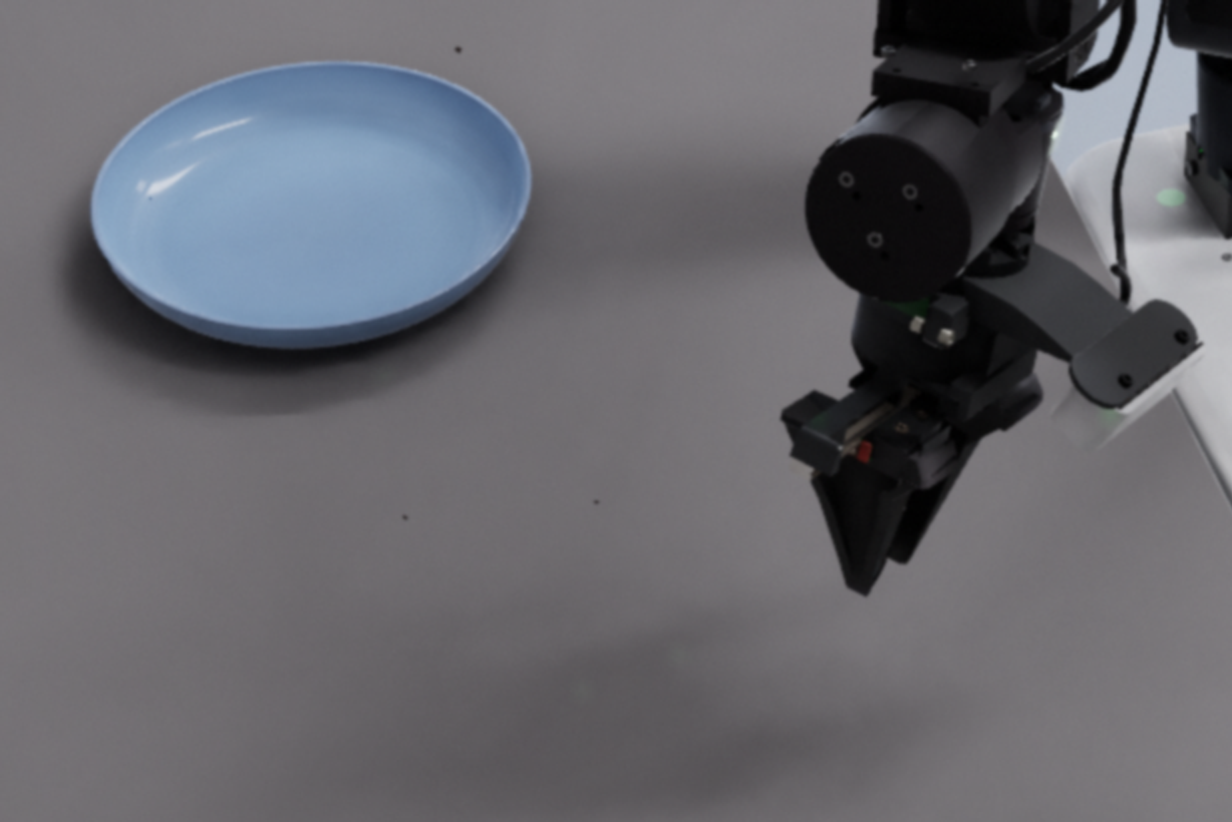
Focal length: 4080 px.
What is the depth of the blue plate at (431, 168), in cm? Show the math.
Physical size: about 19.7 cm
Edges: (94, 229), (532, 180)
Size in pixels = sqrt((532 - 94)^2 + (229 - 180)^2) = 441 px
Distance from the camera = focal length * physical size / size in pixels = 4080 * 19.7 / 441 = 182.3 cm
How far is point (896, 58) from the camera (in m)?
1.390
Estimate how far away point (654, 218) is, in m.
1.857
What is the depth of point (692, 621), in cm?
165.3
